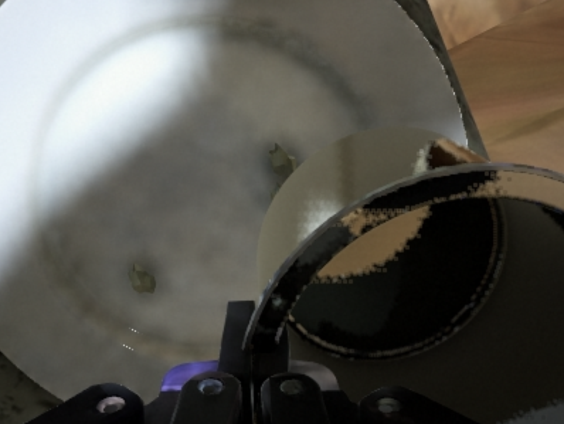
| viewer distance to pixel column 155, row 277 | 30 centimetres |
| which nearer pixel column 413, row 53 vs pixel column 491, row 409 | pixel column 491, row 409 |
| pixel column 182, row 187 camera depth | 29 centimetres |
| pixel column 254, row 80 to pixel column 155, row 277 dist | 10 centimetres |
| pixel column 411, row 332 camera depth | 24 centimetres |
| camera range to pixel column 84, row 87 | 28 centimetres |
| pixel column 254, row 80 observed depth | 28 centimetres |
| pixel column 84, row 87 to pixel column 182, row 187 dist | 6 centimetres |
